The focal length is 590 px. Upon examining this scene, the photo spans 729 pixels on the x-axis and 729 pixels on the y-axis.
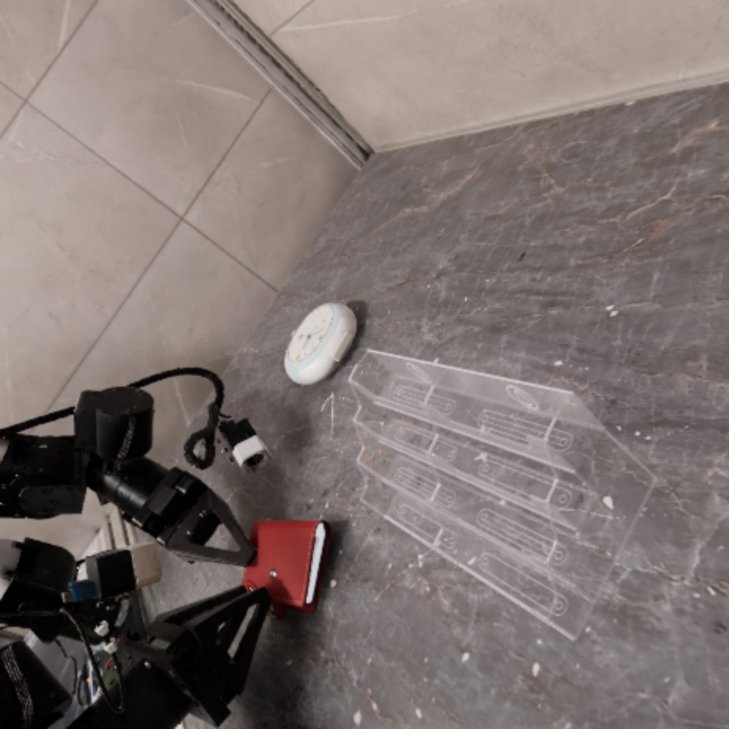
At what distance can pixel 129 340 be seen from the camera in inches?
38.49

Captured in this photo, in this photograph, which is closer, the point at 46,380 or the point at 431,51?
the point at 431,51

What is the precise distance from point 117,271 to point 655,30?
78.2 centimetres

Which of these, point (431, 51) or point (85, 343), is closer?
point (431, 51)

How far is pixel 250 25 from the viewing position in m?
0.93

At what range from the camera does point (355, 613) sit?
1.499 feet

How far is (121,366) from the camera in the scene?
3.218 feet

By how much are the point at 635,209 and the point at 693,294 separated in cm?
11.3

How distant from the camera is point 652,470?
345 millimetres

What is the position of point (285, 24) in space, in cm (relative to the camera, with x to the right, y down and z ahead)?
(-11.6, -49.2, 88.5)

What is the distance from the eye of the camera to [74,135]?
0.88 meters

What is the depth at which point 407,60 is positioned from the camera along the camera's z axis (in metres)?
0.78

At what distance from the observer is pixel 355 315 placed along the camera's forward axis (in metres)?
0.73

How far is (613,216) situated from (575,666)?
0.34m

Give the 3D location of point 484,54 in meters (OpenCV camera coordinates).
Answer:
(0.134, -0.345, 0.678)

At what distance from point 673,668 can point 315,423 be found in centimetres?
44.0

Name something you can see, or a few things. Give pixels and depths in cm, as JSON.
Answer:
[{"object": "clear acrylic rack", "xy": [454, 500], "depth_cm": 39.4}, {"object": "red card holder", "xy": [291, 588], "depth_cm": 50.3}]
